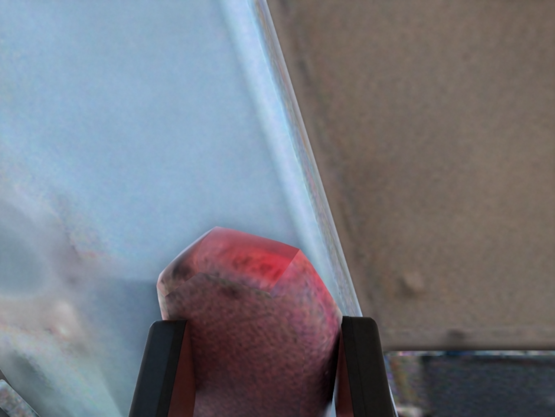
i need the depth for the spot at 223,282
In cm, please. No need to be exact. It's about 10 centimeters away.
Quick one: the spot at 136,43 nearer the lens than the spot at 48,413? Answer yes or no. Yes
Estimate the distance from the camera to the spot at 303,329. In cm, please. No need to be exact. Depth: 10 centimeters.
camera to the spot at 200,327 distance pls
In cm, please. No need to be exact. I'd say 11 centimeters.
